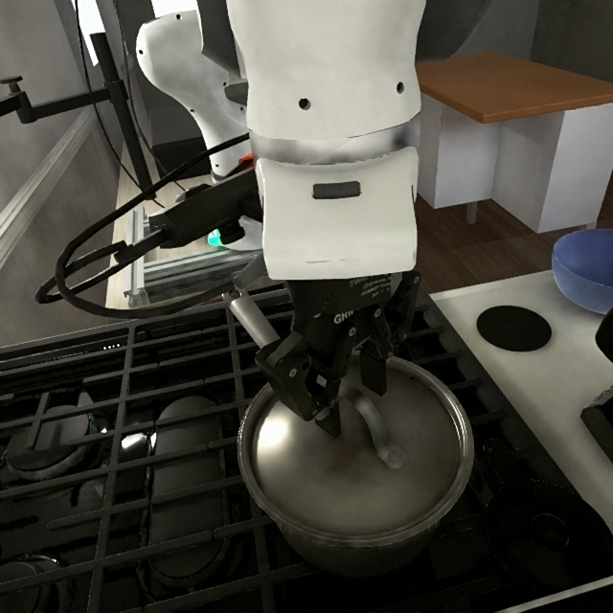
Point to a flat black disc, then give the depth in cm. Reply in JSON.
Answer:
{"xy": [534, 331], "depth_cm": 64.6}

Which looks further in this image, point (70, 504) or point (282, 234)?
point (70, 504)

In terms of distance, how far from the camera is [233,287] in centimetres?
22.9

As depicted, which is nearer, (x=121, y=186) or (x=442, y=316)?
(x=442, y=316)

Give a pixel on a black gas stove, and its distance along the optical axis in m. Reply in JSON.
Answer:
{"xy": [81, 337], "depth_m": 0.691}

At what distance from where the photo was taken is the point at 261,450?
38.9 centimetres

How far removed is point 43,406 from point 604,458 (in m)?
0.66

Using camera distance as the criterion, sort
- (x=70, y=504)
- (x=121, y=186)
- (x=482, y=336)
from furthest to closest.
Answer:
(x=121, y=186) → (x=482, y=336) → (x=70, y=504)

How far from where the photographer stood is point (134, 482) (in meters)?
0.56

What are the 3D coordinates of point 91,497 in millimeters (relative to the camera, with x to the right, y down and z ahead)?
(-256, 228, 547)

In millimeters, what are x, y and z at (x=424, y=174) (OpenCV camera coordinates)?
(531, -591, 2061)

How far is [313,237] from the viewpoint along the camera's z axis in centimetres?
18.5

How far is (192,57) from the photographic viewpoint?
0.68 metres

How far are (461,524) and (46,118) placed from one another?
1.73 metres

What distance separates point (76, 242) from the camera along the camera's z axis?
0.27 meters

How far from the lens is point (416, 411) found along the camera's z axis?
0.40m

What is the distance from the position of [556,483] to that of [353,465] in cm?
22.3

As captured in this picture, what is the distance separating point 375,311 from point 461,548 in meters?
0.30

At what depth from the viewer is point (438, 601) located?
37.0 cm
